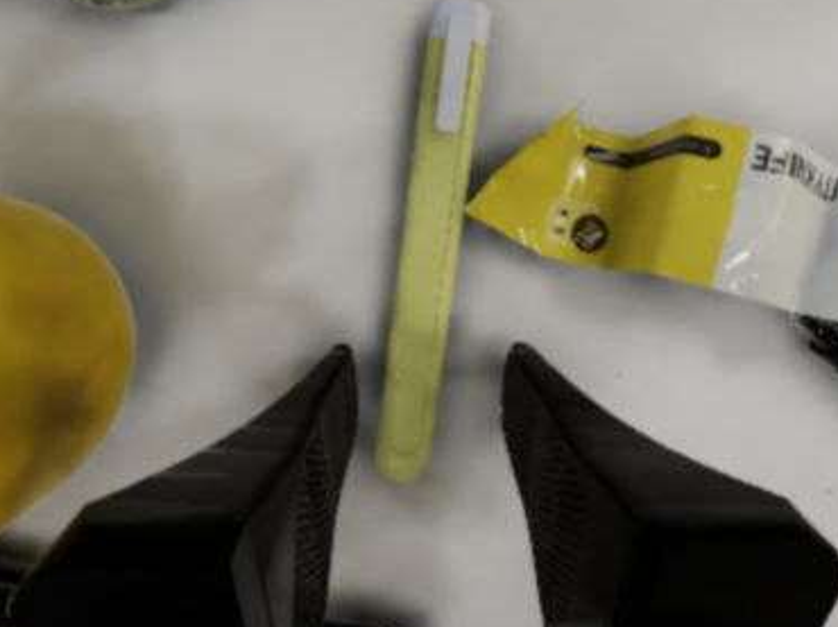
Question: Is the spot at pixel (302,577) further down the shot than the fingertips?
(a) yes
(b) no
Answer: a

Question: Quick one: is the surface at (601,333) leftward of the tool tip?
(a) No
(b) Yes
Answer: a

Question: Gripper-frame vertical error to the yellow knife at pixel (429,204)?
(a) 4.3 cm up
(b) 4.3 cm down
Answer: a

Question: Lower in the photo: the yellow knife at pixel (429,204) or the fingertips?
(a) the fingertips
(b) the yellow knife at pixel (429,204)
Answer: a

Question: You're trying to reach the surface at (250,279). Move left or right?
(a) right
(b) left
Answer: b

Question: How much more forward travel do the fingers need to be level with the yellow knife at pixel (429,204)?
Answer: 1.0 cm.

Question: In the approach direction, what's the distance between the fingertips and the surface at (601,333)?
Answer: 0.9 cm.

